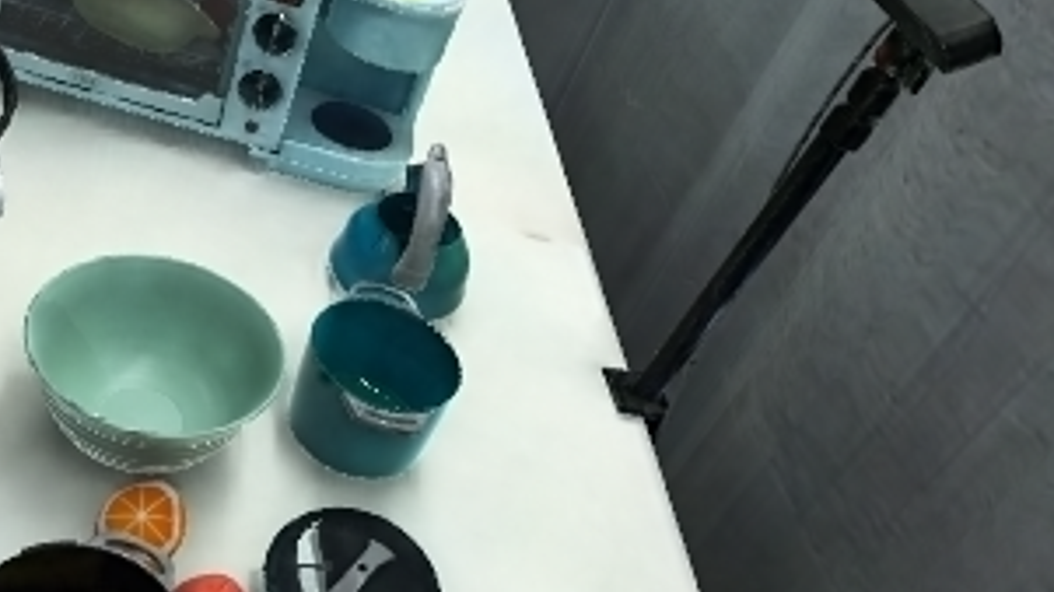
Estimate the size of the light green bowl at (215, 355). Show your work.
Real size ~ 15.9 cm
Edge pixels: (49, 407), (258, 303)
Size in pixels = sqrt((258 - 49)**2 + (407 - 303)**2) = 233 px
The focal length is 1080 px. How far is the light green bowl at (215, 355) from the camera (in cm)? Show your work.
Distance = focal length * real size / size in pixels = 1080 * 15.9 / 233 = 73.7 cm
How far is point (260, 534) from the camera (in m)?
0.712
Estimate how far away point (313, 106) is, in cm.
106.8
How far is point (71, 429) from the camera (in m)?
0.666
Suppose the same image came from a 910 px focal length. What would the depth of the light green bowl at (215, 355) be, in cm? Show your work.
Distance = focal length * real size / size in pixels = 910 * 15.9 / 233 = 62.1 cm
